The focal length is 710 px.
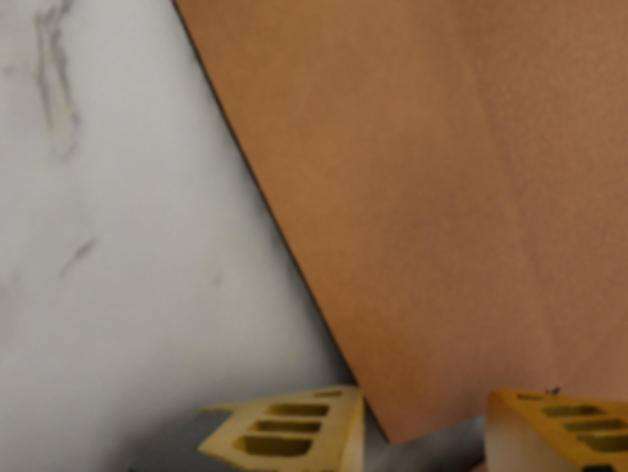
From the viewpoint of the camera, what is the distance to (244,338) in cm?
12.8

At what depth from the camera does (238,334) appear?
4.98 inches

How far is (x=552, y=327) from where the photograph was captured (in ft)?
0.540

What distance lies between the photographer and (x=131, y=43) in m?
0.100

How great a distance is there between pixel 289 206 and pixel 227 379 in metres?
0.034

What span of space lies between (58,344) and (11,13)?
0.165ft

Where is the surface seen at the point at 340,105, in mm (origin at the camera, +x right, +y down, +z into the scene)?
(4, -22, 119)

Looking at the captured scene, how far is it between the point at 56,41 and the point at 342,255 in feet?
0.203

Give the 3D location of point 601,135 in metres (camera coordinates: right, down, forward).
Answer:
(0.070, -0.024, 0.162)

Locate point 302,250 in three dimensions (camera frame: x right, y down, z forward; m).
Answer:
(-0.002, 0.003, 0.122)

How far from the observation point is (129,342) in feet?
0.372

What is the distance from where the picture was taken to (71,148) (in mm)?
99

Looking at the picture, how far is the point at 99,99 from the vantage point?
3.93 inches

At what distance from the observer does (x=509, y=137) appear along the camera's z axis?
5.60 inches

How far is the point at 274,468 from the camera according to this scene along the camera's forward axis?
0.277ft
